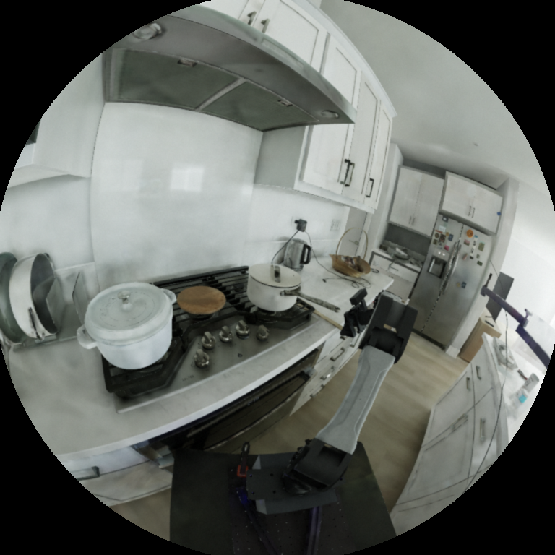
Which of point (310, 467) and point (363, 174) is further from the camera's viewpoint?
point (363, 174)

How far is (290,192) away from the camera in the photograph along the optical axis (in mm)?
1171

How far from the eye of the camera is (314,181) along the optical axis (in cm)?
79.8

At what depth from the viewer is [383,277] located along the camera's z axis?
150.9 cm

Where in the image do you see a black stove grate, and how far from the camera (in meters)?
(130, 383), 0.310 meters

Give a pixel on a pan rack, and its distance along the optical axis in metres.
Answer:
(63,320), 0.394 metres

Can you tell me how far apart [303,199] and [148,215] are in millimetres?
991

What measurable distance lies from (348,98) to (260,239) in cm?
100.1

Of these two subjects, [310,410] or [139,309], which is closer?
[139,309]

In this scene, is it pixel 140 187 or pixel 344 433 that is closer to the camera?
pixel 344 433

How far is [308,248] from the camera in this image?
1.184 metres

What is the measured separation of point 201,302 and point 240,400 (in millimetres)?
354

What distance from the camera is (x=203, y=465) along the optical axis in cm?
33.9

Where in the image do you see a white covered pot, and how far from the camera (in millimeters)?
(149, 355), 351 millimeters

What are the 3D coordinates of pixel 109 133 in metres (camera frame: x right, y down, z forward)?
(-0.596, -0.511, 0.374)

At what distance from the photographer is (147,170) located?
0.555m

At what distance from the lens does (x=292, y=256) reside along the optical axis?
4.008 ft

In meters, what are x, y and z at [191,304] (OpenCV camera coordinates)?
(-0.297, 0.093, 0.627)

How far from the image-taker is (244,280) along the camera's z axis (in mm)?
1036

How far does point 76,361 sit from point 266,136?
1.186m
